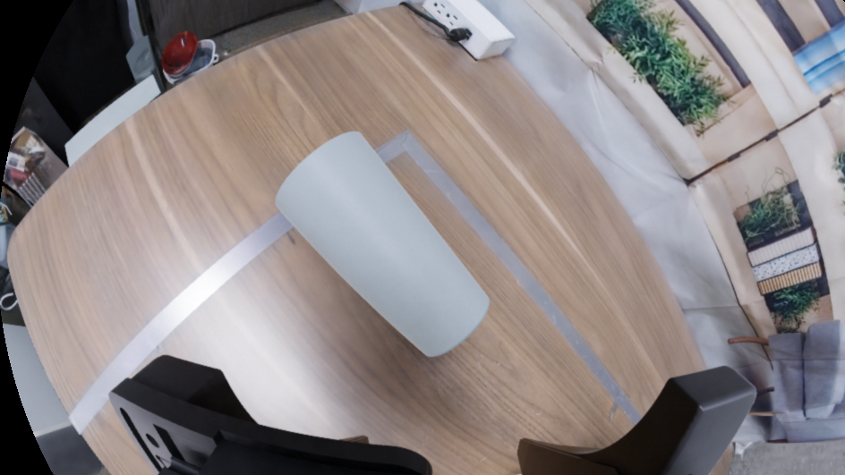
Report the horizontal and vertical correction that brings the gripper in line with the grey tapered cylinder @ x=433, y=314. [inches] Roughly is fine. Move the gripper 0 in left and 1 in up.
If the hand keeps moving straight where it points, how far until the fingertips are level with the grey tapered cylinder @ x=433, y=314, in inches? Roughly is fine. That'd be 4 in.
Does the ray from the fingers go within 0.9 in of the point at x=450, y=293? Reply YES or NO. NO
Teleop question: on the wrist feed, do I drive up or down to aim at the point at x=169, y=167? Up, in its own frame.
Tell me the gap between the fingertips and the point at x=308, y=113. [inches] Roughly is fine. 13 in.
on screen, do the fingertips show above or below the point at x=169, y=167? In the frame, the fingertips are below the point at x=169, y=167.
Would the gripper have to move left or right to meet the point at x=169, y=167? I'm going with left.
